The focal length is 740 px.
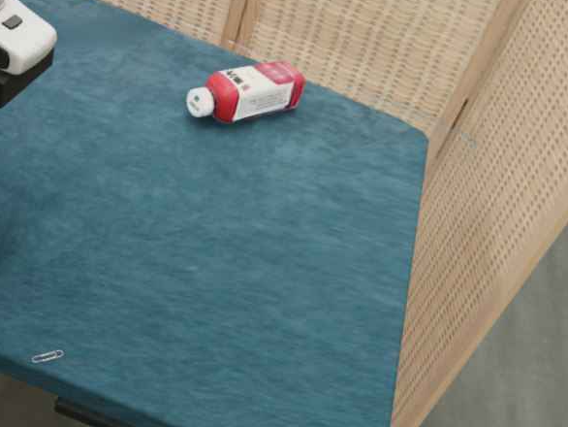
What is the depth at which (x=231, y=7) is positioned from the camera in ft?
5.095

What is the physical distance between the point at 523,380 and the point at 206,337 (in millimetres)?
1397

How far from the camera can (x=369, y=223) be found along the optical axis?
0.989 metres

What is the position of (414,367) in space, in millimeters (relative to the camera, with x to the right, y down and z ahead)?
(252, 296, 1433)

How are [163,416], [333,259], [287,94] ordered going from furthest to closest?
[287,94] > [333,259] > [163,416]

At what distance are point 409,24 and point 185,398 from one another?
99.2cm

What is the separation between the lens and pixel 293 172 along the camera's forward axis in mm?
1026

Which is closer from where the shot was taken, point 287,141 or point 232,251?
point 232,251

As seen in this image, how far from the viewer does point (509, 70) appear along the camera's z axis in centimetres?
133.8

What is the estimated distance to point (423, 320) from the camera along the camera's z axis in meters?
1.447

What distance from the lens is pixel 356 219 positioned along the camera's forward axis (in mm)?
987

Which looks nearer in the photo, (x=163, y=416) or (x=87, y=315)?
(x=163, y=416)

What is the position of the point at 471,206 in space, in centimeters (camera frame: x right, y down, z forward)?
(34.4, -1.3, 135.5)

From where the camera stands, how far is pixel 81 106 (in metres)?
0.996

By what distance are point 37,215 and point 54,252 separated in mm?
59

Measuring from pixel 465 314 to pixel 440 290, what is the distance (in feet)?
0.436

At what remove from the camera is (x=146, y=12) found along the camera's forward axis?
1.615m
